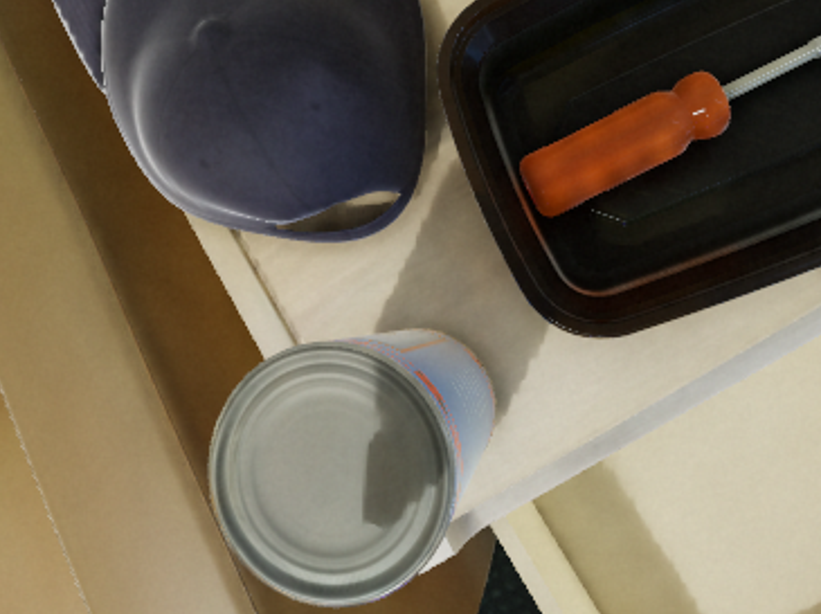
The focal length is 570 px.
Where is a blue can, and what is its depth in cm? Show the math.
Pixel: (349, 448)
Endpoints: (277, 591), (401, 331)
Size in pixels = √((401 − 277)² + (591 − 331)²) = 288 px
Real size ≈ 8.8 cm
Depth = focal length × real size ÷ size in pixels = 570 × 8.8 ÷ 288 = 17.4 cm
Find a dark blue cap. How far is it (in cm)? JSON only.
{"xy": [291, 46], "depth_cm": 21.7}
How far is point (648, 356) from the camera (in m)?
0.258
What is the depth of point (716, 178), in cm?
25.3
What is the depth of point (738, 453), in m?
0.417
